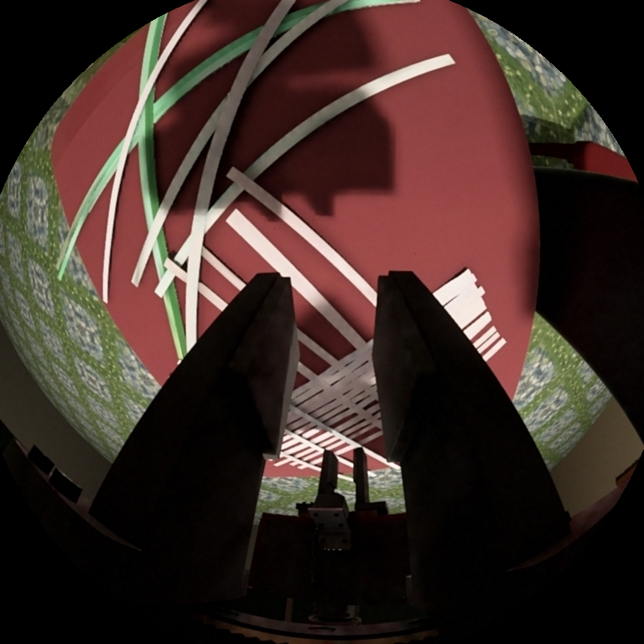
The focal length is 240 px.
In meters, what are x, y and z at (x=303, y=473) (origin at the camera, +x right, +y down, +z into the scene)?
(-0.032, 0.256, 0.347)

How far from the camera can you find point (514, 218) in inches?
5.09

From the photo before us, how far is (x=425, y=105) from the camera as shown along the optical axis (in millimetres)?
98

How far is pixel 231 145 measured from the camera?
12.1cm

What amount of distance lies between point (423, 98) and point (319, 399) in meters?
0.27

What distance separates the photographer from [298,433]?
273 millimetres

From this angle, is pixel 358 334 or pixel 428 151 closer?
pixel 428 151

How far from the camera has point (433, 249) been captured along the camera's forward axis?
0.15m

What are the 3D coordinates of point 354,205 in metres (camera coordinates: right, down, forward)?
(0.021, -0.075, 0.141)

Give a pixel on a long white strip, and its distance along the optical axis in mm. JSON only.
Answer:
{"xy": [126, 145], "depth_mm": 107}

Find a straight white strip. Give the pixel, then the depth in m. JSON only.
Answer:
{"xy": [342, 438], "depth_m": 0.268}

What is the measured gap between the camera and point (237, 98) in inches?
3.80

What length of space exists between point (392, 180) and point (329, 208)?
46mm

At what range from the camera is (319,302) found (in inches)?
7.00

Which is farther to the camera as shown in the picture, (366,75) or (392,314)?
(366,75)

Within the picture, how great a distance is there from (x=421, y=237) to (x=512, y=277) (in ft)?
0.31

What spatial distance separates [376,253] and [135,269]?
212 mm

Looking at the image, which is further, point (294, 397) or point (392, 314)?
point (294, 397)

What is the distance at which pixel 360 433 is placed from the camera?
10.52 inches
